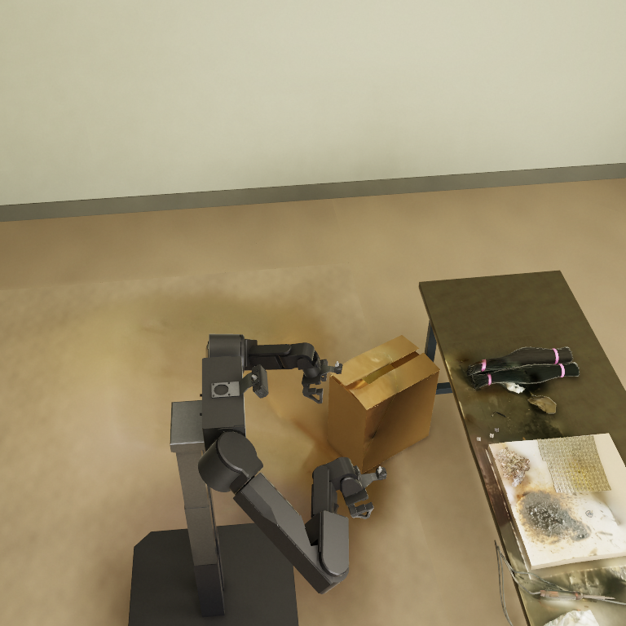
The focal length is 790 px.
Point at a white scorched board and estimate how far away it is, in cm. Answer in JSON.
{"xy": [573, 536], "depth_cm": 243.5}
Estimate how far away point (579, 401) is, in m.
2.88
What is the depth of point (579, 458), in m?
2.65
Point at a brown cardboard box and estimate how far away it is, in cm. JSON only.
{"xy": [403, 394], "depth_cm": 340.3}
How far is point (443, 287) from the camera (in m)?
3.35
